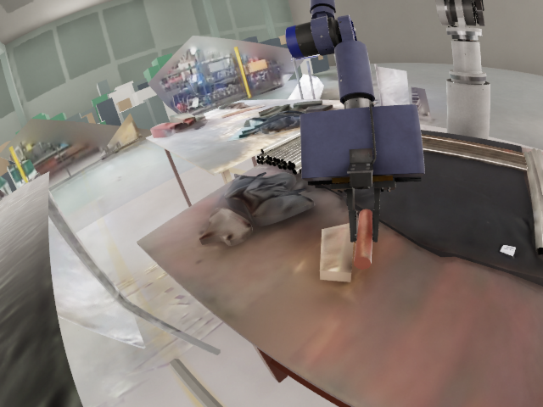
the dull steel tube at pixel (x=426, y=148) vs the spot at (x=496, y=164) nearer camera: spot at (x=496, y=164)
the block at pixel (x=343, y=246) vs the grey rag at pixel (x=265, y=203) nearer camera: block
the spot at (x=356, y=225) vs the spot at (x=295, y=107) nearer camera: spot at (x=356, y=225)
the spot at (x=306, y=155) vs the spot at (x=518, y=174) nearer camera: spot at (x=306, y=155)
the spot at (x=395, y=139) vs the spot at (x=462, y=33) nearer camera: spot at (x=395, y=139)
